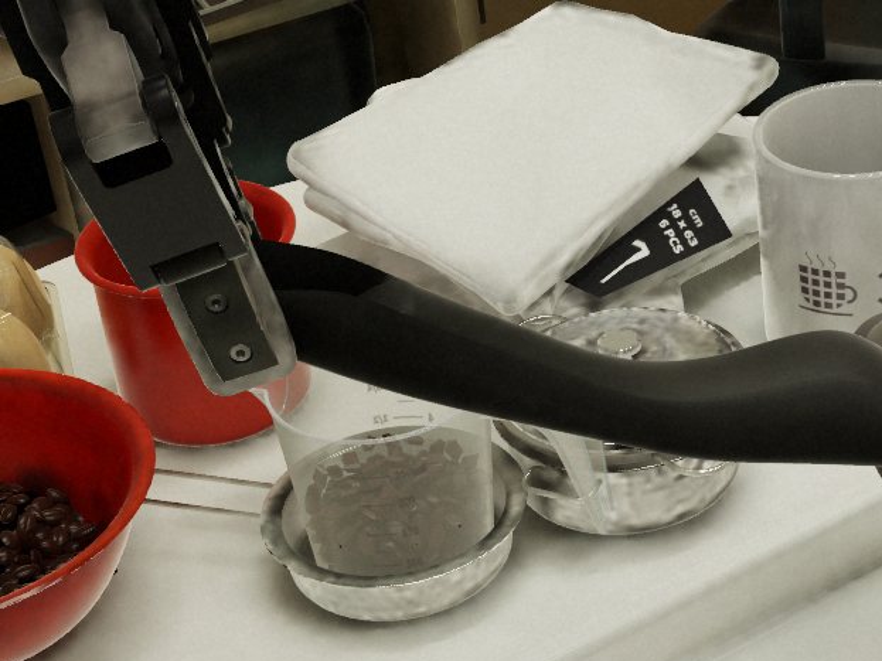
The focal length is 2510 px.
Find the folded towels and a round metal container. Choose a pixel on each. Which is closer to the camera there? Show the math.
Folded towels: pixel (591, 125), depth ≈ 108.1 cm
Round metal container: pixel (626, 456), depth ≈ 92.3 cm
Compare the depths: 92.3 < 108.1
Answer: round metal container
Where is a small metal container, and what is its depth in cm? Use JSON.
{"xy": [381, 606], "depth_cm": 91.7}
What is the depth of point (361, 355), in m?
0.582
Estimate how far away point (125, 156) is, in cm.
49.7
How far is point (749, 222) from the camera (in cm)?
109.1
